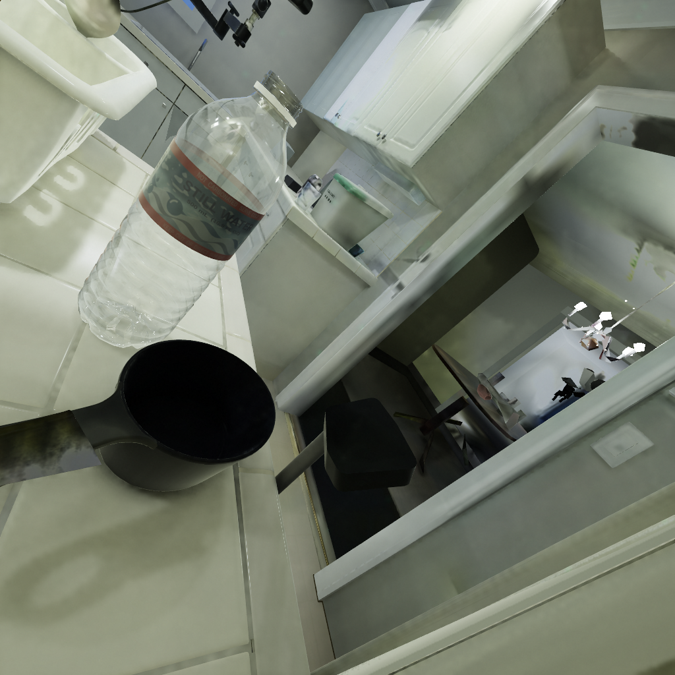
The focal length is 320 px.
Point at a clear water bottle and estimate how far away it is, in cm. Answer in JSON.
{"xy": [157, 268], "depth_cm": 18.8}
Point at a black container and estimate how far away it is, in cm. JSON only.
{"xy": [221, 421], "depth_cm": 23.6}
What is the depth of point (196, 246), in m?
0.186
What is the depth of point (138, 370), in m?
0.182
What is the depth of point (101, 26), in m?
0.305
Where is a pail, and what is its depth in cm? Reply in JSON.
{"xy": [344, 223], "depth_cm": 147.9}
